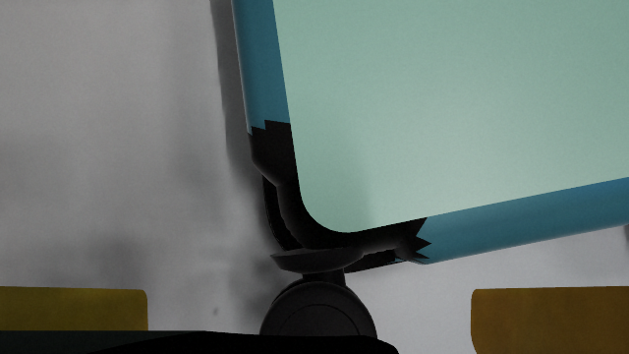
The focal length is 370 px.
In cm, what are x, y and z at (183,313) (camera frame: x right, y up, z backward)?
(-9.4, -9.7, -26.3)

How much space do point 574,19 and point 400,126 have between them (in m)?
0.106

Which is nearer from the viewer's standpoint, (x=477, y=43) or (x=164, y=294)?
(x=477, y=43)

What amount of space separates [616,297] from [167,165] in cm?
27.1

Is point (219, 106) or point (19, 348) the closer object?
point (19, 348)

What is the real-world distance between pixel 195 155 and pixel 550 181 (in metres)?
0.226

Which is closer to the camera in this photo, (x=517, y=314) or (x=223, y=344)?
(x=223, y=344)

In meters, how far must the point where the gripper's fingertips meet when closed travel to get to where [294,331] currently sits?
0.090

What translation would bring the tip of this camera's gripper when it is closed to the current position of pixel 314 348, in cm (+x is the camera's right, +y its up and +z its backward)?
(0.2, 2.7, 7.9)

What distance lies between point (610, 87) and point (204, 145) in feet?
0.816

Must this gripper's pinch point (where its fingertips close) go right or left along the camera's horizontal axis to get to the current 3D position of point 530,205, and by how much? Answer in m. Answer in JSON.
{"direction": "right", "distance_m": 0.106}

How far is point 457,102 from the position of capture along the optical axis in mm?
185

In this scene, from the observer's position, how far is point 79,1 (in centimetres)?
28.8

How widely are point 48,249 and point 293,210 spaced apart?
0.199 meters

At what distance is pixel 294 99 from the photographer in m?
0.187

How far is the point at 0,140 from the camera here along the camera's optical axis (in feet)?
0.902

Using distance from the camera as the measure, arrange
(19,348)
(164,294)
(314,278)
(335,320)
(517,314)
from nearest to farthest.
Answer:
(19,348) → (517,314) → (335,320) → (314,278) → (164,294)

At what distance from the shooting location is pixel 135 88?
281mm

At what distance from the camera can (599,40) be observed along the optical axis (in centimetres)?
18.7

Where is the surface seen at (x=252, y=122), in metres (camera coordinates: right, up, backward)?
(-0.033, 0.029, -0.194)

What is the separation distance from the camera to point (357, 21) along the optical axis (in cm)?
19.2

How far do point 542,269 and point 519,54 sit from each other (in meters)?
0.167

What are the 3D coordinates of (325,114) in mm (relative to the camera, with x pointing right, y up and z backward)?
(6, 31, -186)

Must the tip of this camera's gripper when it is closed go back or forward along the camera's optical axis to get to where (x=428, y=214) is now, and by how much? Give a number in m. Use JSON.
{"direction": "forward", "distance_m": 0.082}

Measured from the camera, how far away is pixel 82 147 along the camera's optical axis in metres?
0.275

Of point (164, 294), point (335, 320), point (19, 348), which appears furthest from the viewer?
point (164, 294)

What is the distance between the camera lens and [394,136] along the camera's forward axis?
0.183 metres
